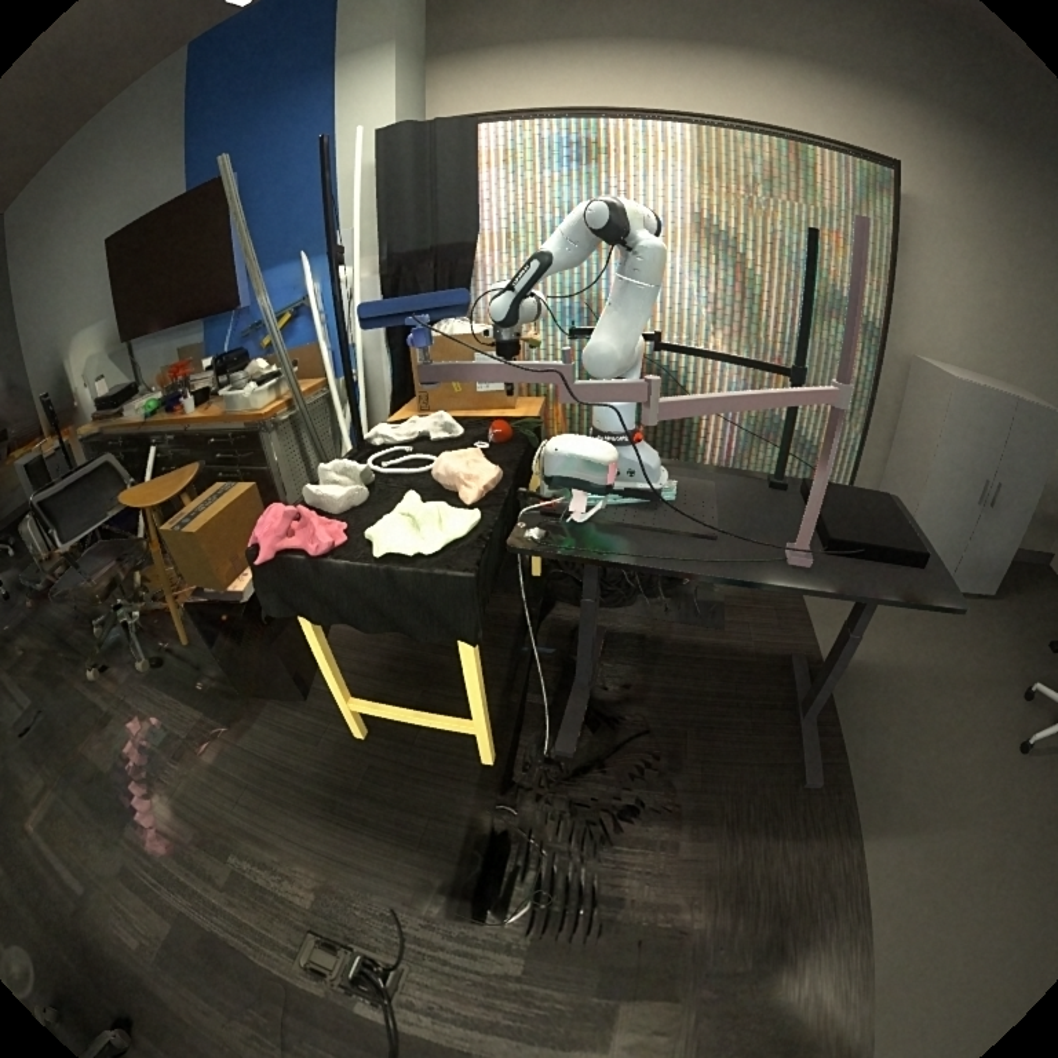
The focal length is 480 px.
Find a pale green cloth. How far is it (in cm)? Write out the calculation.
Location: (415, 524)
Edges: (373, 525), (480, 517)
Size in pixels = √((480 − 373)² + (525 − 517)²) = 107 px
Real size ≈ 25.5 cm
Distance = focal length × real size / size in pixels = 480 × 25.5 / 107 = 114.4 cm
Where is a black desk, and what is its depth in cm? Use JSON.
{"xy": [918, 583], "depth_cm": 91.8}
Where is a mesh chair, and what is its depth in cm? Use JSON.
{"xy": [64, 518], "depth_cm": 136.1}
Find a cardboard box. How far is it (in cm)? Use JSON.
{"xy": [214, 539], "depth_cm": 135.6}
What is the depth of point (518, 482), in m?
1.39
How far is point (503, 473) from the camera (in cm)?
134.3
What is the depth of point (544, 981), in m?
0.86
